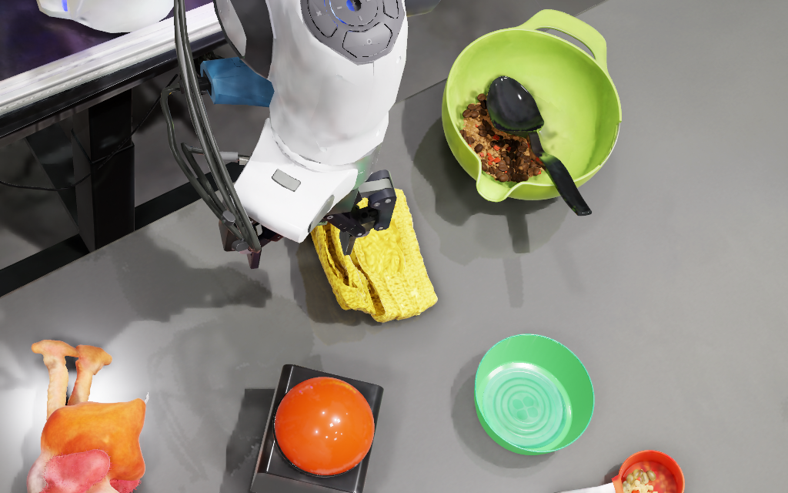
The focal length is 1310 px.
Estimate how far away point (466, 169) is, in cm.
133.3
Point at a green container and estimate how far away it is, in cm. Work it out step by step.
Pixel: (542, 373)
Opposite edges: (521, 334), (545, 453)
Size in the image = √((545 − 521)² + (453 − 334)²) = 121 px
Actual size ≈ 11.8 cm
Depth = focal length × actual size ÷ size in the image = 1310 × 11.8 ÷ 121 = 127.8 cm
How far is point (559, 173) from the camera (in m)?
1.303
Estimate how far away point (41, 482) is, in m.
1.140
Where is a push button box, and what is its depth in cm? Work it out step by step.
Pixel: (307, 435)
Opposite edges: (265, 426), (371, 451)
Size in the image = √((371 − 265)² + (451 − 426)²) = 109 px
Actual size ≈ 9.7 cm
Depth = focal length × actual size ÷ size in the image = 1310 × 9.7 ÷ 109 = 116.6 cm
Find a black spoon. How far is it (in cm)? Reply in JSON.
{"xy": [503, 94], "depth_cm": 141.3}
